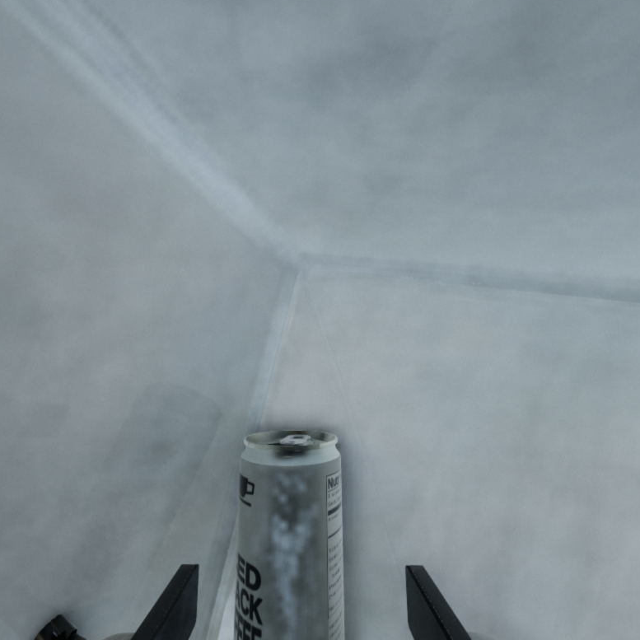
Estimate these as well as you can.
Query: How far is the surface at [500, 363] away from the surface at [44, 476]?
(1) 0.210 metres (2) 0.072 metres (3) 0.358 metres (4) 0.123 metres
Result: (1)
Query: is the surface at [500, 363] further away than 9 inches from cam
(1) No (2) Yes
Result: (1)
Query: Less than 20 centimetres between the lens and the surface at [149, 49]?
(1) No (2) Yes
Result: (2)
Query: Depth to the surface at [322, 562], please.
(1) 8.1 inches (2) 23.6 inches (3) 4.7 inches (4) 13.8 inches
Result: (3)
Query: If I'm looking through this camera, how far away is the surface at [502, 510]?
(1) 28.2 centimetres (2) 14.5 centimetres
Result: (2)
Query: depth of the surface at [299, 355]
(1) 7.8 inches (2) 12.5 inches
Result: (1)
